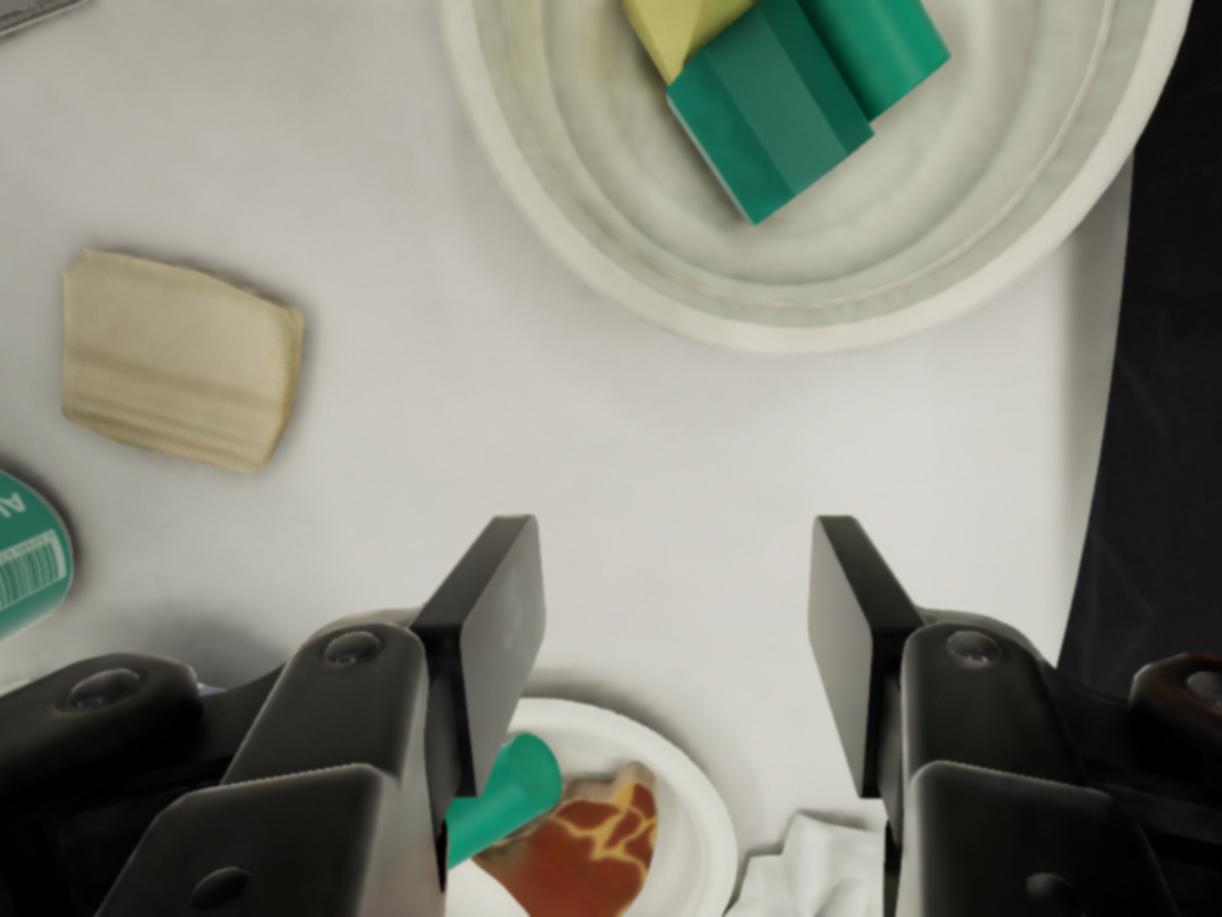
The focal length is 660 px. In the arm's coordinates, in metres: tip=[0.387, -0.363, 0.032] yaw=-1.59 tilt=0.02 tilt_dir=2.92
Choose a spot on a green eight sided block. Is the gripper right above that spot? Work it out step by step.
Green eight sided block: at (764, 159)
Where the gripper would land: (683, 403)
Offset right in the picture ≈ 0.021 m
Offset up in the picture ≈ 0.070 m
Picture right, in the arm's axes = (cos(yaw), sin(yaw)) = (cos(-1.59), sin(-1.59)) = (-0.019, -1.000)
Picture up, in the arm's axes = (-sin(yaw), cos(yaw)) = (1.000, -0.019)
Move = offset right × picture right + offset up × picture up = 0.021 × (-0.019, -1.000) + 0.070 × (1.000, -0.019) = (0.070, -0.022) m
Goal = tip + move = (0.387, -0.363) + (0.070, -0.022) = (0.457, -0.385) m
Length of the move = √(0.070² + (-0.022)²) = 0.073 m
Lined up (within 0.02 m)? 0.073 ≥ 0.02, so no
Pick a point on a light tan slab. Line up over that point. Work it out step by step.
Light tan slab: at (225, 343)
Where the gripper would land: (683, 403)
Offset right in the picture ≈ -0.144 m
Offset up in the picture ≈ 0.022 m
Picture right, in the arm's axes = (cos(yaw), sin(yaw)) = (cos(-1.59), sin(-1.59)) = (-0.019, -1.000)
Picture up, in the arm's axes = (-sin(yaw), cos(yaw)) = (1.000, -0.019)
Move = offset right × picture right + offset up × picture up = -0.144 × (-0.019, -1.000) + 0.022 × (1.000, -0.019) = (0.025, 0.144) m
Goal = tip + move = (0.387, -0.363) + (0.025, 0.144) = (0.412, -0.219) m
Length of the move = √(0.025² + 0.144²) = 0.146 m
Lined up before the move (within 0.02 m)? 0.146 ≥ 0.02, so no
